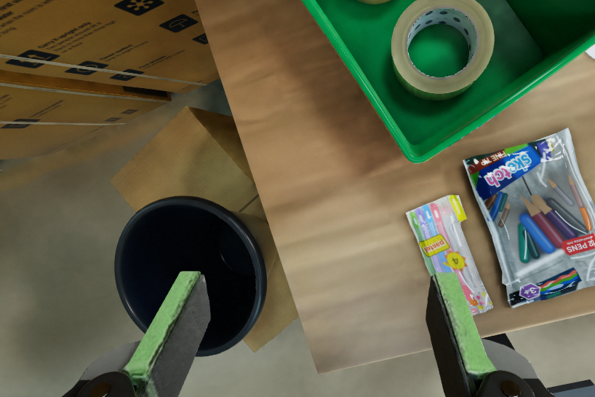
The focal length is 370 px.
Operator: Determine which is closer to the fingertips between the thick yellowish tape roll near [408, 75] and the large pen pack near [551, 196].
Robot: The thick yellowish tape roll.
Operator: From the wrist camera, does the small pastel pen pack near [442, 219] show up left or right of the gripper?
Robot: Right.
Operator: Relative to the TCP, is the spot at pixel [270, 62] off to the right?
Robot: No.
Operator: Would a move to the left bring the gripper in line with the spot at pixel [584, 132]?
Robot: No.
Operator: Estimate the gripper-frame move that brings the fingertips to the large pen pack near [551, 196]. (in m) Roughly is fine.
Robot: Right: 0.26m / down: 0.12m / forward: 0.27m.
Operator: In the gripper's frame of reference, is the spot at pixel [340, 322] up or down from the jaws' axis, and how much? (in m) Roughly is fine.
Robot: Down: 0.31m.
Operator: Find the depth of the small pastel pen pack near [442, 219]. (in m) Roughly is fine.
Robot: 0.47m.
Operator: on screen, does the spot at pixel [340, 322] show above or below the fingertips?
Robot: Below.
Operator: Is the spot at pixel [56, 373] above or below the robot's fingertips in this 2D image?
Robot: Below.
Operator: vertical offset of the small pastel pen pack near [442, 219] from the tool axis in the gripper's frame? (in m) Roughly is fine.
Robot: Down: 0.16m.
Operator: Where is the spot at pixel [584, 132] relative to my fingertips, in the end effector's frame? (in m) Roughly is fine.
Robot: Right: 0.30m / down: 0.05m / forward: 0.31m.
